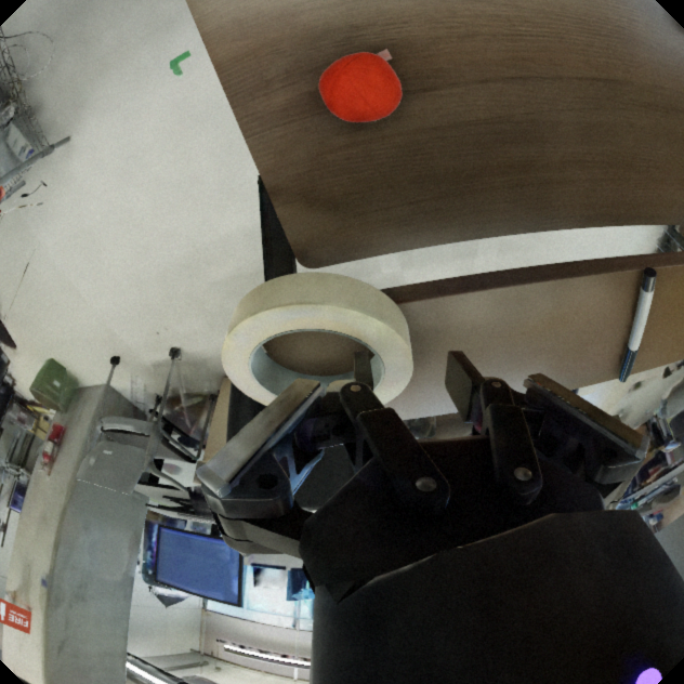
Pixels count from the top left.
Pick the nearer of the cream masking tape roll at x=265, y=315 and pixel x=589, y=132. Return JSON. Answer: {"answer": "cream masking tape roll at x=265, y=315"}
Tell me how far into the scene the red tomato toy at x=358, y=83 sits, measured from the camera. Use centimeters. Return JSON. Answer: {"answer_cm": 15}
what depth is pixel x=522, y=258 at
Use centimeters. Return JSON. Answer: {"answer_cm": 108}
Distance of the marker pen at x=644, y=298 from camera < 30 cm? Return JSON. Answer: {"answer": true}
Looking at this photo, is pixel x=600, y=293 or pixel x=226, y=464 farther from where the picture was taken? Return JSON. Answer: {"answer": "pixel x=600, y=293"}
